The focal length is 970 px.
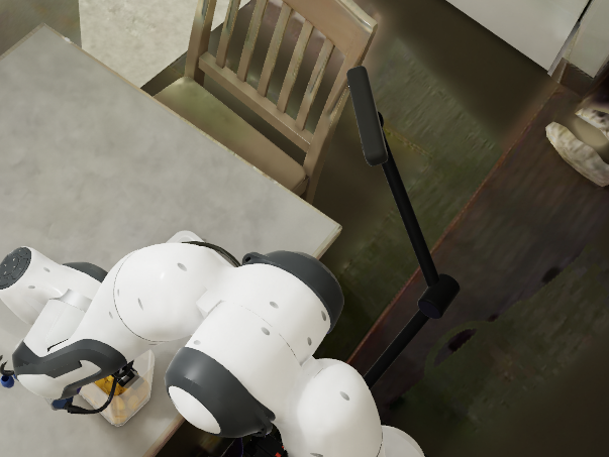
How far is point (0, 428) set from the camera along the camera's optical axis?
157.2 cm

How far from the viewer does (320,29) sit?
2038 millimetres

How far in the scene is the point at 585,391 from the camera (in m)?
2.606

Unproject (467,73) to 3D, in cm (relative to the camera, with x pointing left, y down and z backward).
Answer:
(-51.8, -49.6, -310.6)

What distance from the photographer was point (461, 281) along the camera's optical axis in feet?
8.918

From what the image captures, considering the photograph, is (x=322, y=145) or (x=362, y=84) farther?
(x=322, y=145)

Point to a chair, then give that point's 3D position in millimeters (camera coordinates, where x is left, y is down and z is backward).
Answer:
(322, 2), at (-37, -465, -1999)

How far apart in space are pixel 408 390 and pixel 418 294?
0.287 meters

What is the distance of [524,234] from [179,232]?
1.374 metres

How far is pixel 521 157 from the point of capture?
2968 mm

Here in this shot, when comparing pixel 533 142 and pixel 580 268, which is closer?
pixel 580 268

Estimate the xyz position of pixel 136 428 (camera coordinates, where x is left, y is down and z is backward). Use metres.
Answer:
(0.277, 0.331, -1.606)

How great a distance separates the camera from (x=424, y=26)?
3.178 metres

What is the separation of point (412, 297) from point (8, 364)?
131.1 centimetres

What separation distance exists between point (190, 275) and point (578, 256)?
6.646 ft

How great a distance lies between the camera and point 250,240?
1.815 meters

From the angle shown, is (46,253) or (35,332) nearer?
(35,332)

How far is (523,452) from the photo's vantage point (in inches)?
98.19
